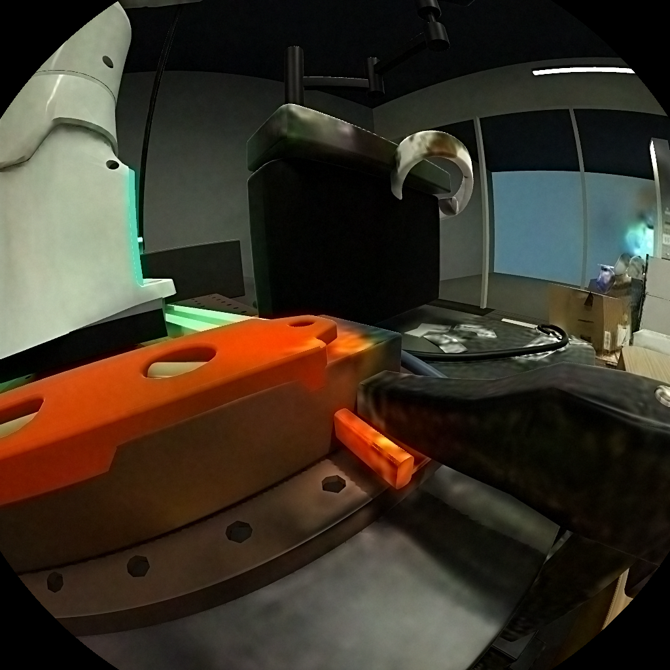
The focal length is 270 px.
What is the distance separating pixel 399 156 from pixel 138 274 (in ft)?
0.53

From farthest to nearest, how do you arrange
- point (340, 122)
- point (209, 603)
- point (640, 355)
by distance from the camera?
point (640, 355) → point (340, 122) → point (209, 603)

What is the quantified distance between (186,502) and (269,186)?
121 millimetres

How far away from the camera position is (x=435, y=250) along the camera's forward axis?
0.21 meters

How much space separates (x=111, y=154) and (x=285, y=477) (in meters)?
0.18

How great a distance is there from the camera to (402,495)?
0.211 ft

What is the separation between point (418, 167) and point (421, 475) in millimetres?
182

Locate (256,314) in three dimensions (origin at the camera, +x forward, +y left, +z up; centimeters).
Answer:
(23.0, 6.7, 1.8)

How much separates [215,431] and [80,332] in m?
0.10

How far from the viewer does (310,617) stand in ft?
0.11

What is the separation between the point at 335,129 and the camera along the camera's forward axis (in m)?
0.10

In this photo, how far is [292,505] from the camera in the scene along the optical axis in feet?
0.18

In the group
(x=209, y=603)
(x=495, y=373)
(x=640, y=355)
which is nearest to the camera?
(x=209, y=603)

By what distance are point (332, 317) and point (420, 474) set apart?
0.06 m

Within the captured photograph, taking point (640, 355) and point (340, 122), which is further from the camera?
point (640, 355)

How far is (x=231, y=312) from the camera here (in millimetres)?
245

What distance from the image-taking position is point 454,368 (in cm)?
14.0

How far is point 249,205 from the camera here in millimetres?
130

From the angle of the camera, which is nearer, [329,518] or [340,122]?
[329,518]

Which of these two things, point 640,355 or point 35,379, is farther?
point 640,355

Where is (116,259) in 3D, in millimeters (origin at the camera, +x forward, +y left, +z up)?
(107, 113, 39)

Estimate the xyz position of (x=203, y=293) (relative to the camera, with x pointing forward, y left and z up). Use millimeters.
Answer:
(364, 190, 60)

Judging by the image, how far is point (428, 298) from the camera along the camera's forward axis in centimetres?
21.9
